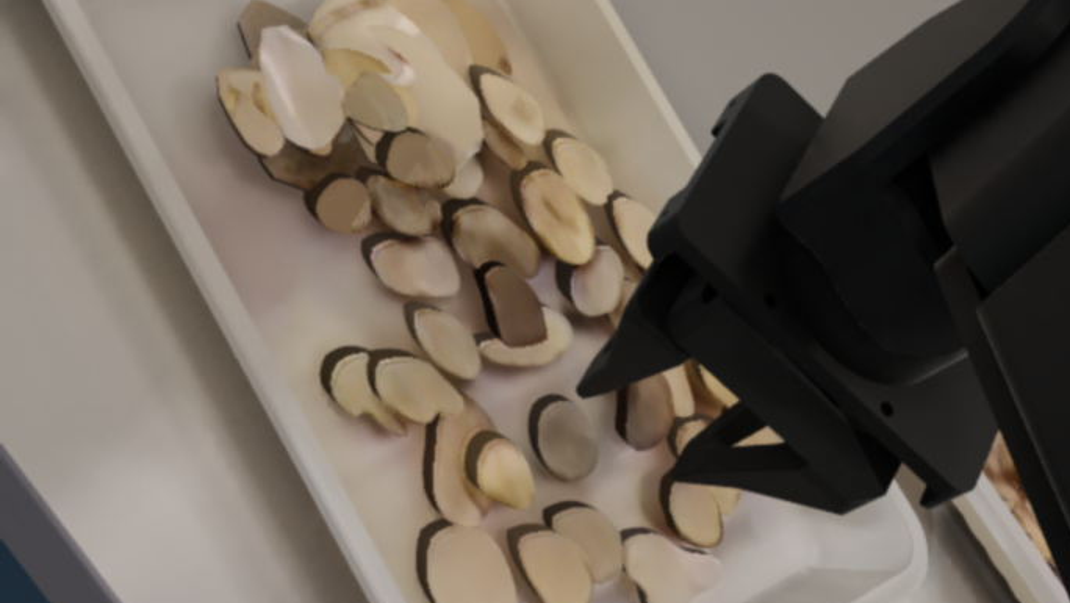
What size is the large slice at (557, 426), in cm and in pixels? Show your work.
Real size ≈ 2.8 cm
Edge pixels: (542, 396), (583, 477)
Size in the image = √((583 − 542)² + (477 − 396)²) = 91 px
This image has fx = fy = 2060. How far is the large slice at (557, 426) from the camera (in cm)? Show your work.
Distance = focal length × real size ÷ size in the image = 2060 × 2.8 ÷ 91 = 63.4 cm
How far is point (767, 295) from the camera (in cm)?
49.4
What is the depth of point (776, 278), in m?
0.50
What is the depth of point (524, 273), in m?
0.61
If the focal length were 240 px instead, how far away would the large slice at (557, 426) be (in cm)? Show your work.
Distance = focal length × real size ÷ size in the image = 240 × 2.8 ÷ 91 = 7.4 cm
